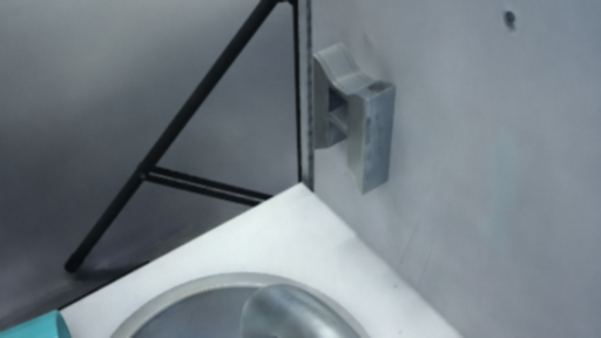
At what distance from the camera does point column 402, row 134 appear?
I'd say 42 centimeters.
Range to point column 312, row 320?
28 centimeters from the camera.
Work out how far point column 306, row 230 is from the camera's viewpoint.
Approximately 52 centimeters.
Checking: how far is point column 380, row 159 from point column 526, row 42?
About 14 centimeters.
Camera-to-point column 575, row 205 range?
Roughly 33 centimeters.
